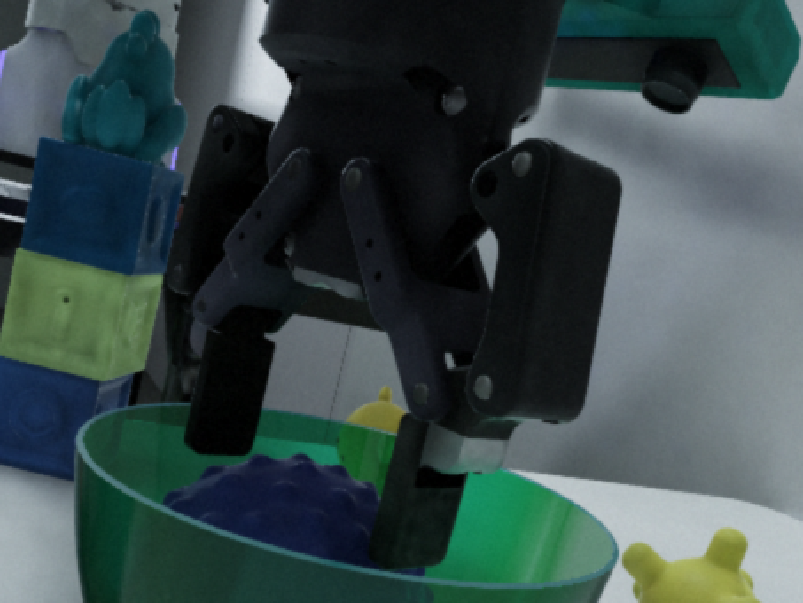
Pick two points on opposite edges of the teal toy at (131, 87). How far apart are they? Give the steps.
Physical size ≈ 7.1 cm
Edge pixels: (115, 154), (151, 10)
Size in the image = √((151 - 115)² + (154 - 10)²) = 148 px
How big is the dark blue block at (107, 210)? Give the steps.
Physical size ≈ 7.3 cm
Edge pixels: (30, 192), (175, 227)
Size in the image = √((175 - 30)² + (227 - 192)²) = 149 px
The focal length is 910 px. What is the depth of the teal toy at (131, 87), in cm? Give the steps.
Depth = focal length × physical size / size in the image = 910 × 7.1 / 148 = 43.7 cm
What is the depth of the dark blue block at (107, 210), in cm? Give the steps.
Depth = focal length × physical size / size in the image = 910 × 7.3 / 149 = 44.6 cm
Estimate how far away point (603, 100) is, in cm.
122.9
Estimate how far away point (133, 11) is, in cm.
73.1
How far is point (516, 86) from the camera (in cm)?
21.8
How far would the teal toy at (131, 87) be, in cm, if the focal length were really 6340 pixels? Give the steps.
Depth = focal length × physical size / size in the image = 6340 × 7.1 / 148 = 304.1 cm
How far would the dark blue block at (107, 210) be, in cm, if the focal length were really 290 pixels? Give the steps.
Depth = focal length × physical size / size in the image = 290 × 7.3 / 149 = 14.2 cm
